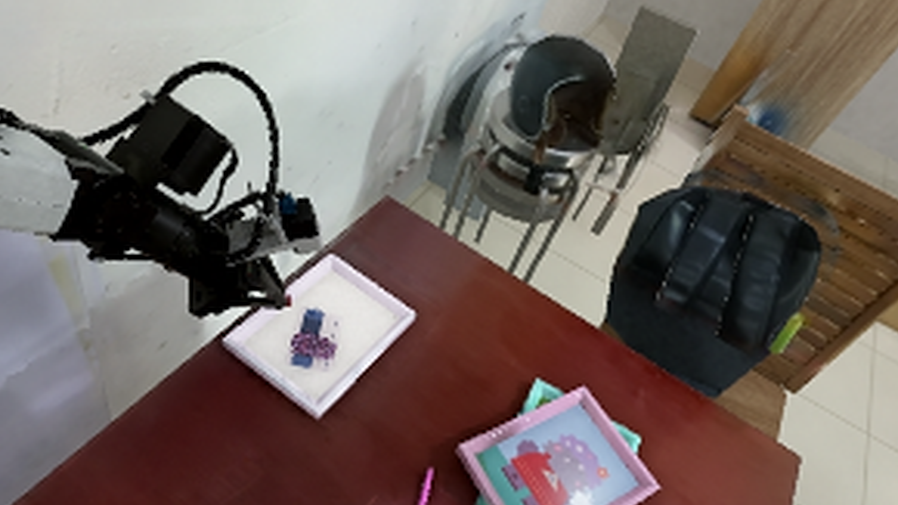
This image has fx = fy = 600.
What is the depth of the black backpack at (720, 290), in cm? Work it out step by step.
Physical size ≈ 34.3 cm
Endpoints: (622, 247), (798, 325)
Apparent size = √((798 - 622)² + (325 - 247)²) = 193 px
Depth = focal length × physical size / apparent size = 600 × 34.3 / 193 = 106.6 cm
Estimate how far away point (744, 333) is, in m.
1.074
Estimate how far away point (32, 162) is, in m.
0.373
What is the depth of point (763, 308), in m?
1.035
